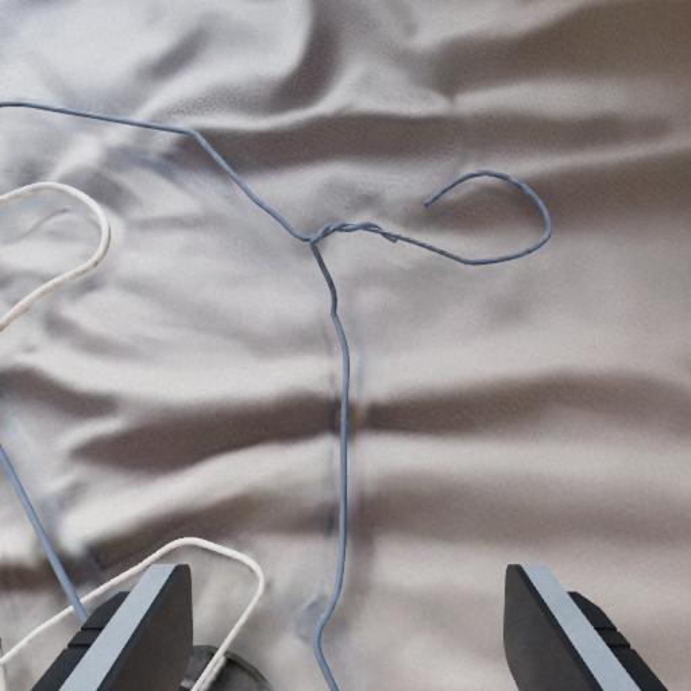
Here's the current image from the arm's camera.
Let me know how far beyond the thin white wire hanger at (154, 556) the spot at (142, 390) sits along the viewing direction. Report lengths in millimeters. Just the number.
26
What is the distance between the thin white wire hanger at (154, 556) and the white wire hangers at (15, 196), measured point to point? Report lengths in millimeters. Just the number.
154
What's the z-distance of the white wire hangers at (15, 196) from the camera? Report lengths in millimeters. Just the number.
202
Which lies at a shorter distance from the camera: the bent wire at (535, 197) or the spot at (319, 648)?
spot at (319, 648)
